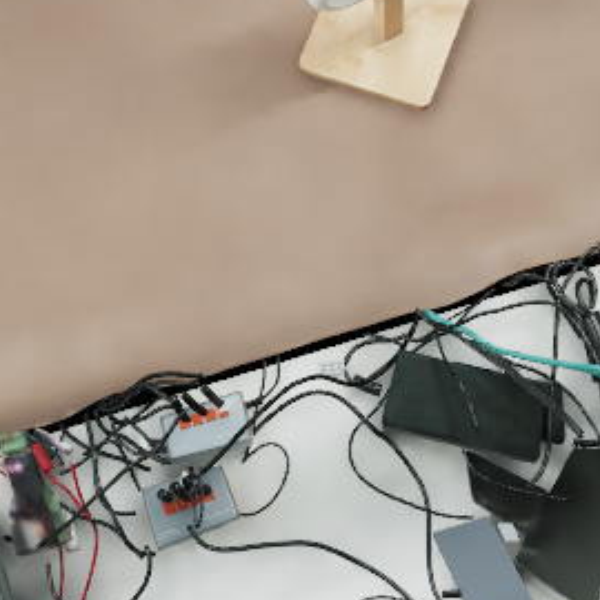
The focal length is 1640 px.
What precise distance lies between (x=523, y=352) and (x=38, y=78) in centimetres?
64.2

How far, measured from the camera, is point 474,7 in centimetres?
190.3

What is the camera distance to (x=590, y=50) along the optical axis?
188.1cm

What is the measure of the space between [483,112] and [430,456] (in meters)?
0.396

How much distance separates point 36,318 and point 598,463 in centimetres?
62.6

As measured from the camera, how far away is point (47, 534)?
174.2cm

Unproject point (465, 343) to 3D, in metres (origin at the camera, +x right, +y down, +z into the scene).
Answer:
(0.174, 0.045, 1.755)

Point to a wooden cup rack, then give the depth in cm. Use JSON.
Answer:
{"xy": [367, 50], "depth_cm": 188.1}

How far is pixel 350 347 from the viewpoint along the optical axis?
1.813 m

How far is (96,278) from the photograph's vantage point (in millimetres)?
1836

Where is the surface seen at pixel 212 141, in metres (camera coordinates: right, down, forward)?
(-0.101, -0.183, 1.874)

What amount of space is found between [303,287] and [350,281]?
2.05 inches

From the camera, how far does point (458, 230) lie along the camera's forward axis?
6.004 feet

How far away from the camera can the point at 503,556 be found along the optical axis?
1722 mm

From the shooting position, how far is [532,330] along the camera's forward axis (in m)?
1.809
